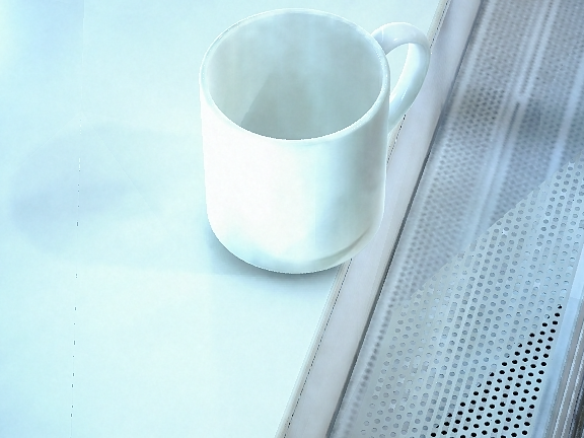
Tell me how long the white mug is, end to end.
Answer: 13.0 centimeters.
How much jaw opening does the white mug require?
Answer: 9.1 centimeters.
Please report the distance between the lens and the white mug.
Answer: 100.5 centimeters.
